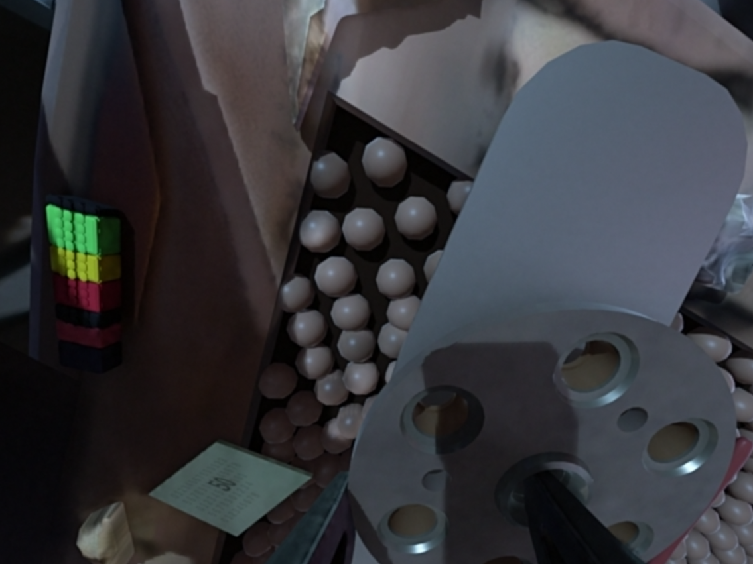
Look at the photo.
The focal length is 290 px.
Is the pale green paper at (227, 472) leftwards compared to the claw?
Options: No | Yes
Yes
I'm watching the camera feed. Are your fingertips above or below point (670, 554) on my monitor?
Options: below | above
above
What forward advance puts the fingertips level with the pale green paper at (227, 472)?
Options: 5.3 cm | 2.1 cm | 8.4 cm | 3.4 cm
5.3 cm
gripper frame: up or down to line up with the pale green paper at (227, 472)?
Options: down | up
down
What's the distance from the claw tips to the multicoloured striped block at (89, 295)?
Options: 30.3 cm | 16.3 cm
16.3 cm
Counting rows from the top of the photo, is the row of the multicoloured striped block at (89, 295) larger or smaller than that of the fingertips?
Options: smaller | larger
smaller
